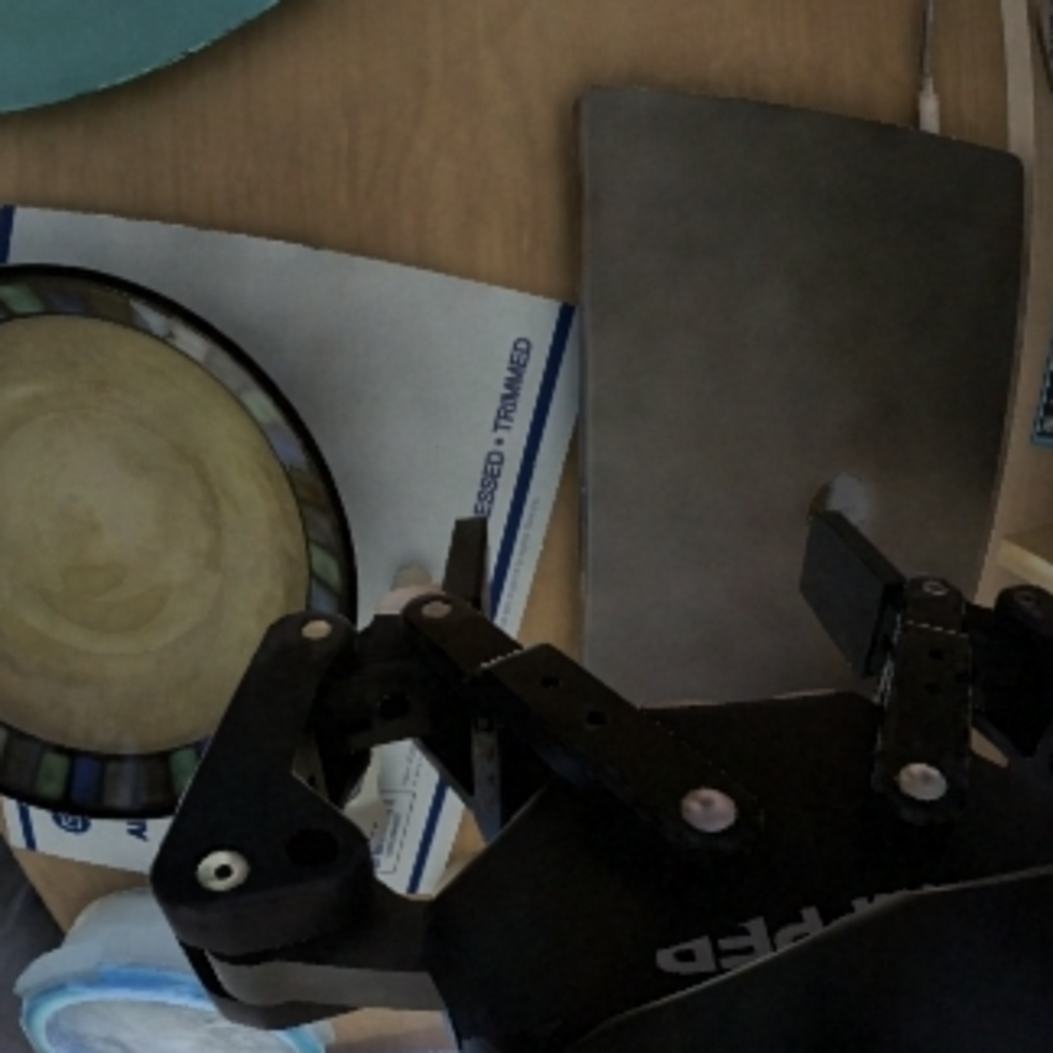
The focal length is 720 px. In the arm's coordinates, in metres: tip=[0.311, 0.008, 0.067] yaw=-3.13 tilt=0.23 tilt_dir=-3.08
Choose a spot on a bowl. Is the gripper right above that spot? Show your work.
Bowl: pixel (40, 417)
Going straight down, the gripper lands at: (515, 414)
Error right in the picture ≈ -0.179 m
Error up in the picture ≈ 0.018 m
Picture right, in the arm's axes = (cos(yaw), sin(yaw)) = (cos(-3.13), sin(-3.13)) = (-1.000, -0.012)
Picture up, in the arm's axes = (-sin(yaw), cos(yaw)) = (0.012, -1.000)
Move = error right * picture right + error up * picture up = -0.179 * (-1.000, -0.012) + 0.018 * (0.012, -1.000) = (0.179, -0.016) m
Goal = tip + move = (0.311, 0.008) + (0.179, -0.016) = (0.490, -0.008) m
Distance to move = sqrt(0.179^2 + (-0.016)^2) = 0.180 m
Lined up (within 0.02 m)? 0.180 >= 0.02, so no
